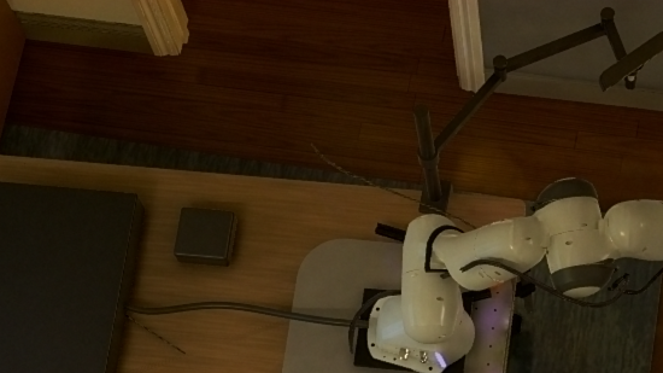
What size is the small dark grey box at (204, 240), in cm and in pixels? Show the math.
Actual span ≈ 12.1 cm
Edge pixels: (202, 264), (208, 208)
Span in the image = √((208 − 202)² + (264 − 208)²) = 56 px
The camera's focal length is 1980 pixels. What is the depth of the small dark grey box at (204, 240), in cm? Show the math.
Depth = focal length × actual span ÷ span in the image = 1980 × 12.1 ÷ 56 = 427.8 cm
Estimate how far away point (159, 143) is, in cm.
525.1
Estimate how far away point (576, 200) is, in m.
3.58
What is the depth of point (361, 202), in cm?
429.3
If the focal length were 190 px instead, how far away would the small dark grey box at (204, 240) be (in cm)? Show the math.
Depth = focal length × actual span ÷ span in the image = 190 × 12.1 ÷ 56 = 41.1 cm
